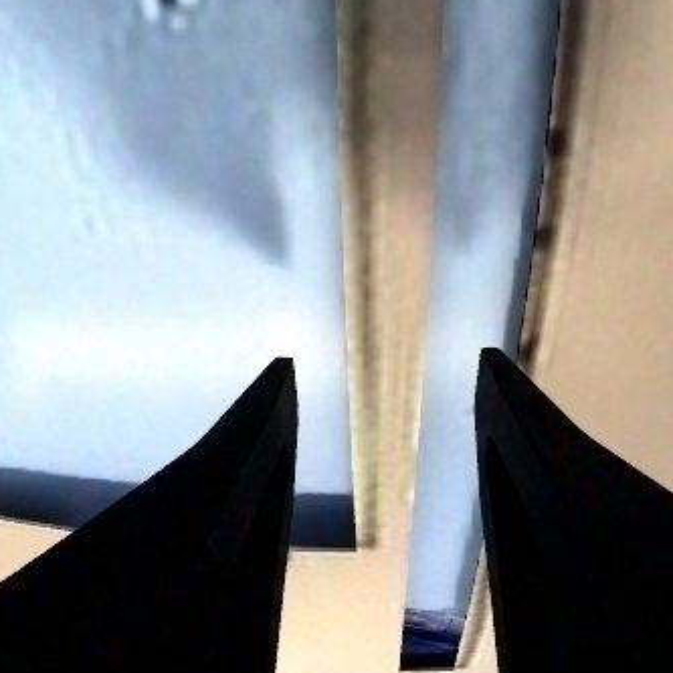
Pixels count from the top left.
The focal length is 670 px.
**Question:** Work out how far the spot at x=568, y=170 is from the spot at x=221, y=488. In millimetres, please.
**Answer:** Somewhere around 75 mm.

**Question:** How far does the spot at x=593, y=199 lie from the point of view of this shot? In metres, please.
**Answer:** Depth: 0.107 m.

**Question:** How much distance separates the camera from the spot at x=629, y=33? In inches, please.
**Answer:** Looks like 3.5 in.

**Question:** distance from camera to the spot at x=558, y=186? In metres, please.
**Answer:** 0.107 m or so.

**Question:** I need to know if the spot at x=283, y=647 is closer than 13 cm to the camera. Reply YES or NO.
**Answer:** NO

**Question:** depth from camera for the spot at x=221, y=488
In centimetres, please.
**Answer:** Close to 7.2 cm.

